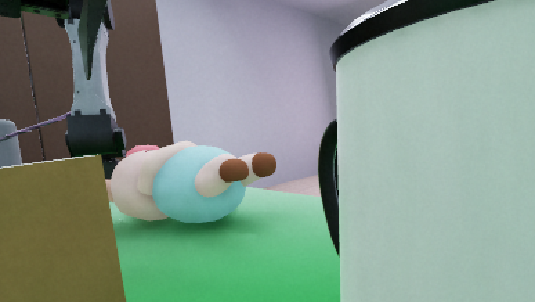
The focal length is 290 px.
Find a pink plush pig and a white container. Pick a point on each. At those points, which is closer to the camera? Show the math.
Pink plush pig: pixel (167, 171), depth ≈ 30.8 cm
White container: pixel (527, 252), depth ≈ 5.0 cm
Comparison: 5.0 < 30.8
Answer: white container
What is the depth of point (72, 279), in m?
0.108
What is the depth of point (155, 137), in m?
1.389
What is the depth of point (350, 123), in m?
0.075
